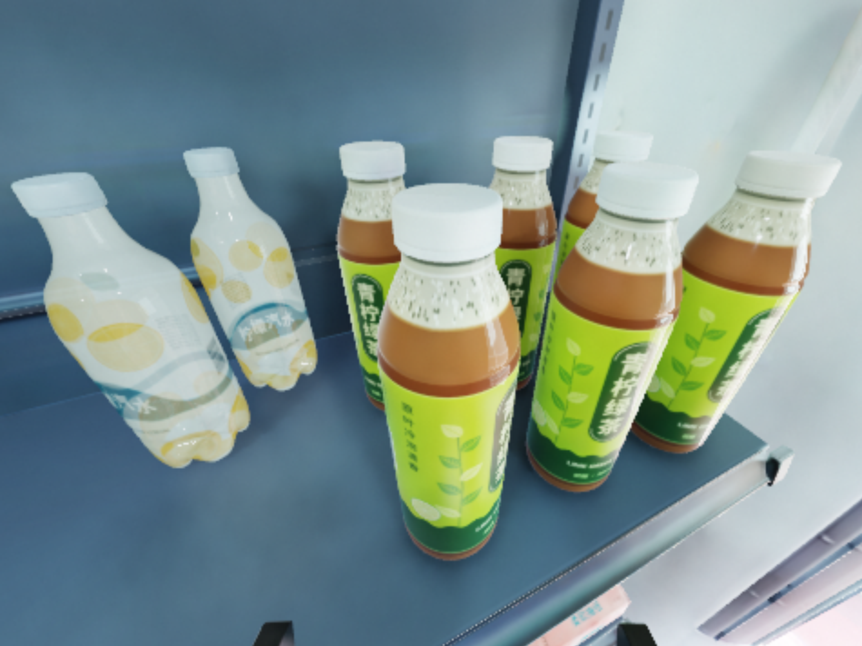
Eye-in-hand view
Operator: Work out where to send the fingers, relative to themselves, to reach the tea bottle near column 441, row 322. Give it in cm. Positive means right and up and forward.
Robot: -0.4, 8.0, 3.0
Operator: Measure the gap from the fingertips to the lemon soda bottle near column 175, row 381. Give it in cm.
Robot: 21.1
Operator: Is the lemon drink bottle near column 262, row 289 right of the gripper or left of it?
Robot: left
Operator: fingertips to the point at column 443, row 494 under 4 cm? (yes/no)
Robot: no
Operator: Homework: given the wrist camera view, must the robot's hand move up or down to point directly at the lemon drink bottle near column 262, row 289?
Robot: up
Operator: How far apart sideways are the gripper tips and the point at column 596, row 283, and in what direction, in cm? Count right as positive.
Robot: 6.8
Operator: You're trying to reach the point at column 699, row 369. Move left or right?
Robot: right
Operator: By how much should the gripper move forward to bring its tips level with the lemon drink bottle near column 262, row 289, in cm?
Robot: 17.7
